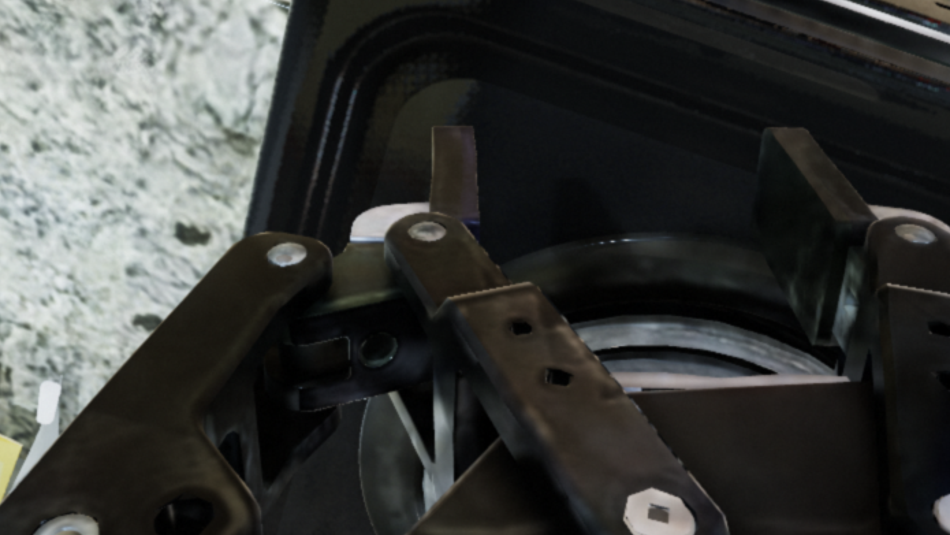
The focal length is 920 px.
wrist-cam fingertip alignment to the stove burner coil at (x=630, y=334) (m; positive means left and down): (-0.018, 0.073)
lateral correction for point (x=224, y=101): left
fingers-to-point (x=130, y=200) vertical offset, gripper frame (m; count down as positive): 0.081
tool tip to point (x=216, y=127) (m): 0.184
lateral correction for point (x=130, y=200): left
